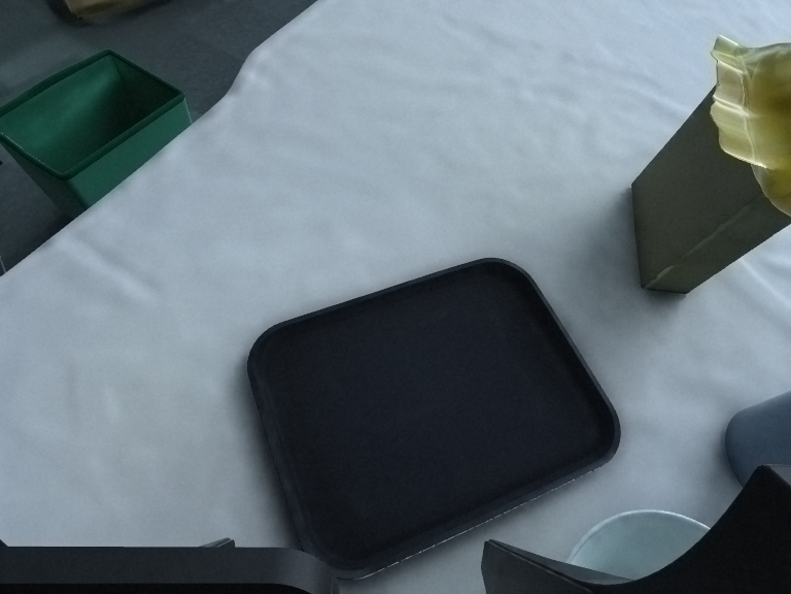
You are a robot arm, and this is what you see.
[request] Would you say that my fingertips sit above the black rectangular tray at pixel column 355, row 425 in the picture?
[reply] No.
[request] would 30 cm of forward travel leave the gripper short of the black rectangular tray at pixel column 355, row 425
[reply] No.
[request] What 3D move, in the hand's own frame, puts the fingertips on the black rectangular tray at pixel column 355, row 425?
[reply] Left: 0.8 cm; down: 5.9 cm; forward: 13.9 cm.
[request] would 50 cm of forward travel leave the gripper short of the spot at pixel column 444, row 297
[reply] No.
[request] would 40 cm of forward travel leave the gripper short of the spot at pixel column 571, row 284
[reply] No.
